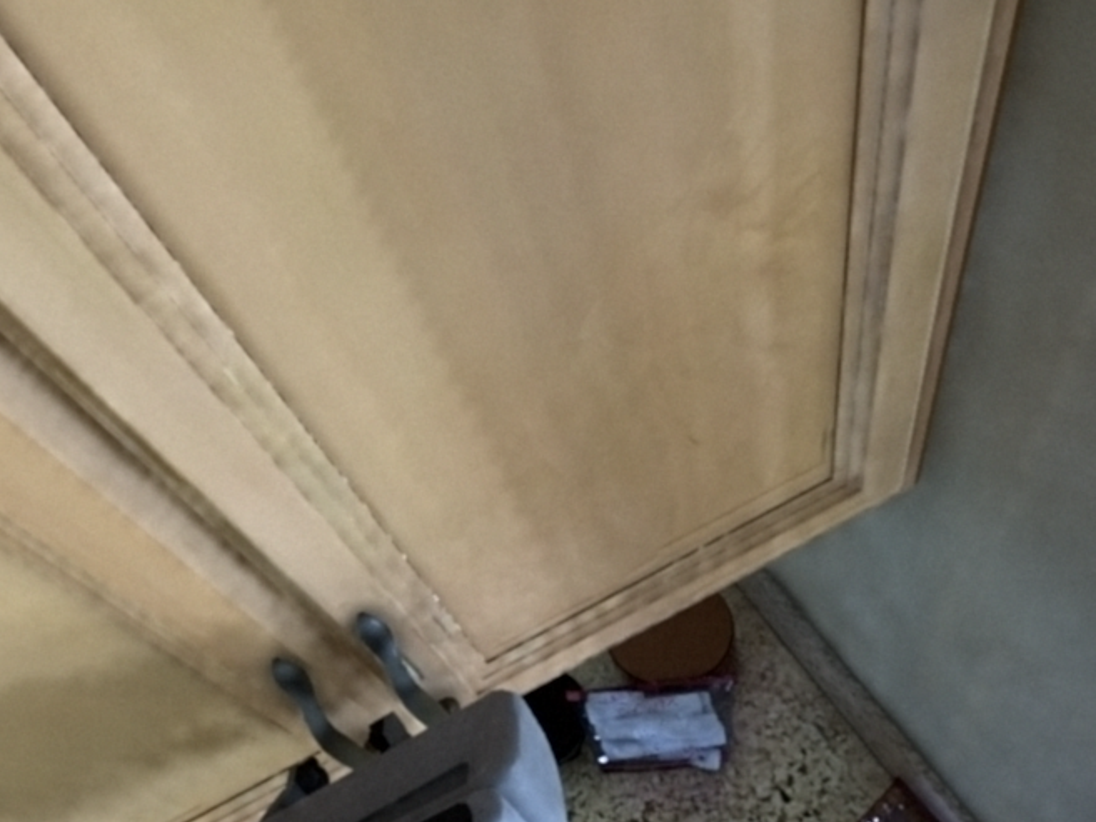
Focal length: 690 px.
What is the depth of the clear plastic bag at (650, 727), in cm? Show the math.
True span ≈ 18.0 cm
Opposite edges: (584, 732), (732, 721)
Apparent span = √((732 - 584)² + (732 - 721)²) = 148 px
Distance = focal length · true span / apparent span = 690 · 18.0 / 148 = 83.9 cm
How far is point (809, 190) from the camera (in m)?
0.276
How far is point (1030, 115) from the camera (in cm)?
28.5
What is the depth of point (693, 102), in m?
0.235
